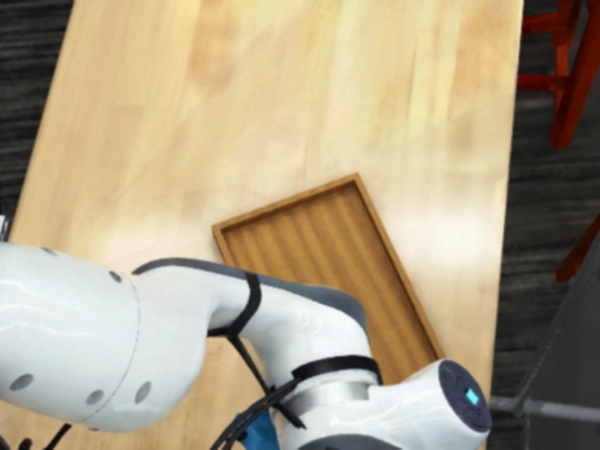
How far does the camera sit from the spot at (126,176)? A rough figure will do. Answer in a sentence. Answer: From the lens, the spot at (126,176) is about 1.4 m away.
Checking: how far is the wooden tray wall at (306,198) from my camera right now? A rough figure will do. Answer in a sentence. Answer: The depth at the wooden tray wall at (306,198) is 1.4 m.
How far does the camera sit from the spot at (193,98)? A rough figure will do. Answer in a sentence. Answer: From the viewpoint of this photo, the spot at (193,98) is 1.5 m away.
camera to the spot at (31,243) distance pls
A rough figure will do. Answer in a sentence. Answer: As far as I can tell, the spot at (31,243) is 1.4 m from the camera.
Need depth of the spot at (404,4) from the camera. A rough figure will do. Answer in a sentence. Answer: In camera coordinates, the spot at (404,4) has a depth of 1.5 m.
